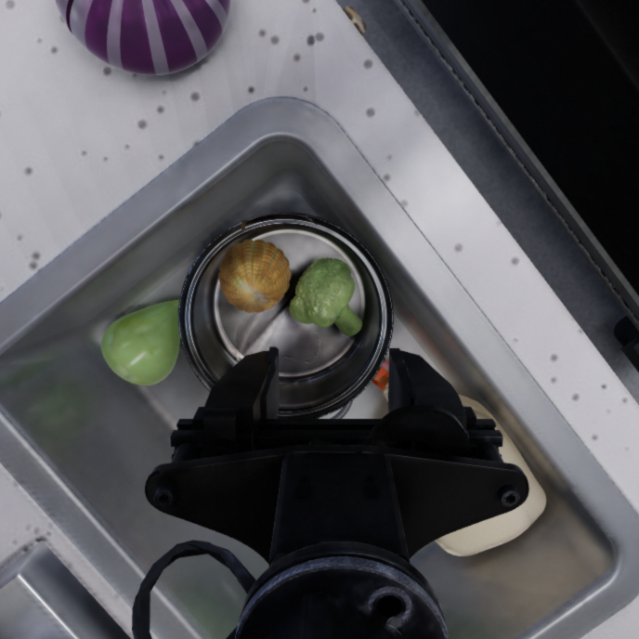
whats closer to the camera the spot at x=537, y=164 or the green broccoli at x=321, y=293
Answer: the green broccoli at x=321, y=293
Give me the range from the camera to the spot at x=26, y=418.
Answer: 22.3 centimetres
How far away from the viewer does the yellow corn at x=246, y=272 sit?
Answer: 22.9 centimetres
What's the depth to the spot at x=149, y=141?
Answer: 18.7 centimetres
Need depth of the spot at x=374, y=176 from the camera.
Answer: 18.9 centimetres
What's the camera's distance to the spot at x=444, y=141?
Answer: 70.6 centimetres
From where this photo was taken, how far away is the spot at x=561, y=292?
Answer: 77.0 centimetres
